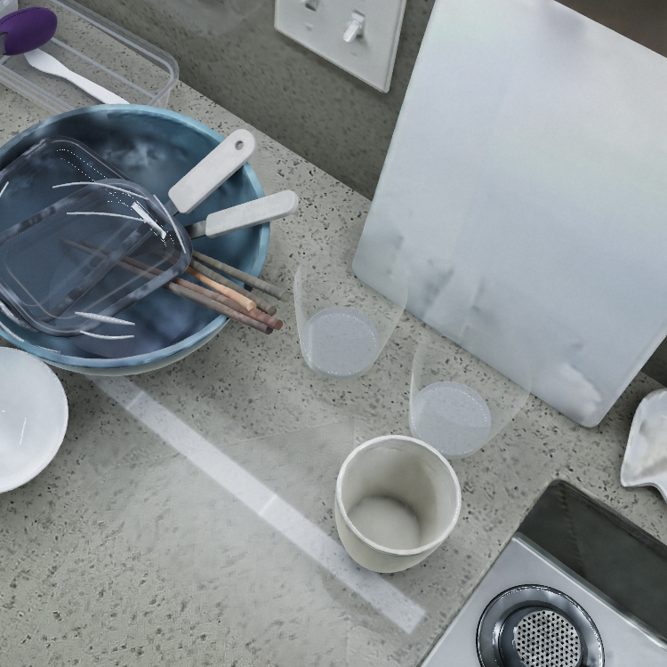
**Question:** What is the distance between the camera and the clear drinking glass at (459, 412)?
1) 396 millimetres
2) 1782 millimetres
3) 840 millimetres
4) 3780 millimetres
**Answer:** 3)

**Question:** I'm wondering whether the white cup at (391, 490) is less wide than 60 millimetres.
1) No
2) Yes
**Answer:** 1)

